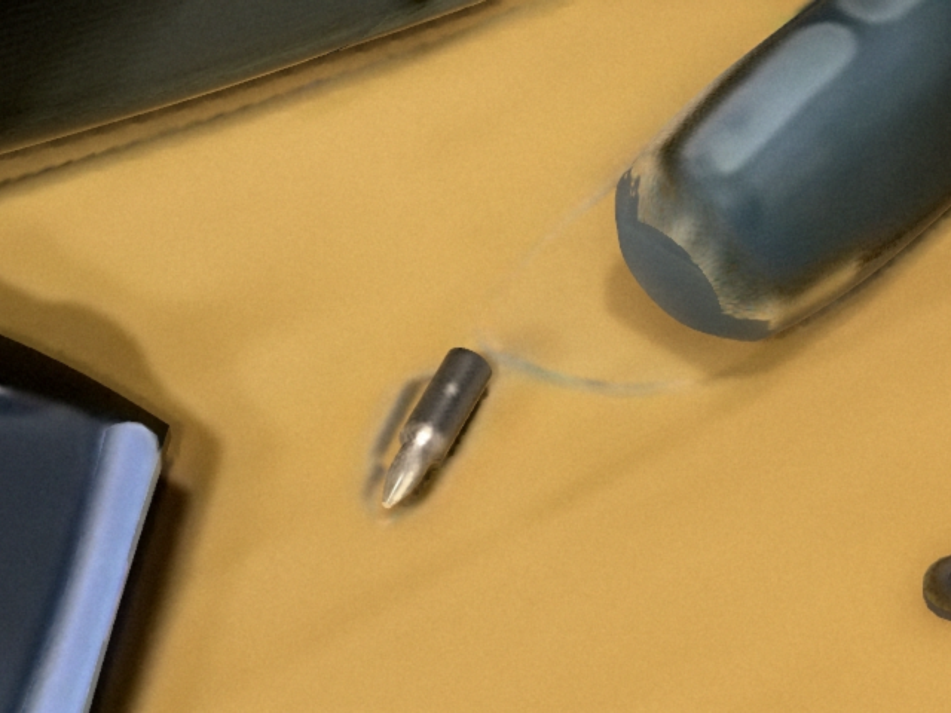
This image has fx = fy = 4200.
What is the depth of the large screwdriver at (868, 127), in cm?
56.1
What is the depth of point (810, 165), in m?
0.537
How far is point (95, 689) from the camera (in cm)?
52.9
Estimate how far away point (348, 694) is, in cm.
52.4
